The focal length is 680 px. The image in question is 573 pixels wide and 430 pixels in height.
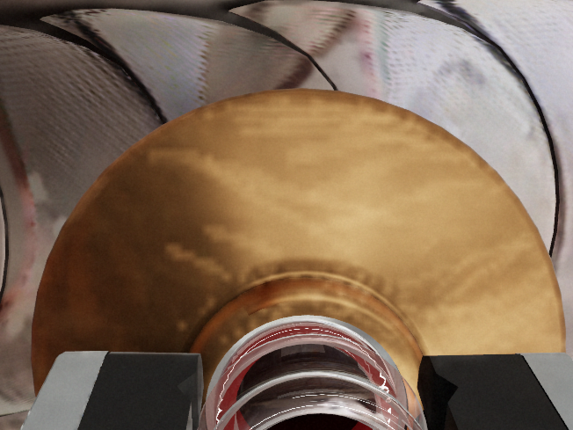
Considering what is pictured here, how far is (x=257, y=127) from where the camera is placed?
91 mm

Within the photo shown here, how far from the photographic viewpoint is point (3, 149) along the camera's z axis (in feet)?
0.90

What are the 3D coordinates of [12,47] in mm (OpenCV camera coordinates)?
(-110, -67, 269)

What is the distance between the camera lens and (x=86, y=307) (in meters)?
0.09

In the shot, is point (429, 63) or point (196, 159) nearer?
point (196, 159)

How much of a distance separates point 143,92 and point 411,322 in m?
0.22

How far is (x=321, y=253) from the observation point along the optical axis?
8.4cm

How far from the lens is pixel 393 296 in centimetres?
8.4

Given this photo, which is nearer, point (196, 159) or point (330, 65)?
point (196, 159)

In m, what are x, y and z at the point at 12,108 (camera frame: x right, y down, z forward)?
(-0.111, -0.043, 0.272)

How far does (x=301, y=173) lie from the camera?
0.289 feet

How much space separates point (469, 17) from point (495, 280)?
0.676 feet

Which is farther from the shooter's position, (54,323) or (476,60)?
(476,60)

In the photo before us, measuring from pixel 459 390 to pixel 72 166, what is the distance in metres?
0.24

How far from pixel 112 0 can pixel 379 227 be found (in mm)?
228

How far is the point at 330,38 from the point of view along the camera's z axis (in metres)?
0.27

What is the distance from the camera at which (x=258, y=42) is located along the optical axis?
0.891 feet

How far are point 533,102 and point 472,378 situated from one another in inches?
9.27

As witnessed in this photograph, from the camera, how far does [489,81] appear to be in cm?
27.6

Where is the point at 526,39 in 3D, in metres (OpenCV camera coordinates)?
(0.096, -0.070, 0.274)

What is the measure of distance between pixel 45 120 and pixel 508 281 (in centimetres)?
22.6
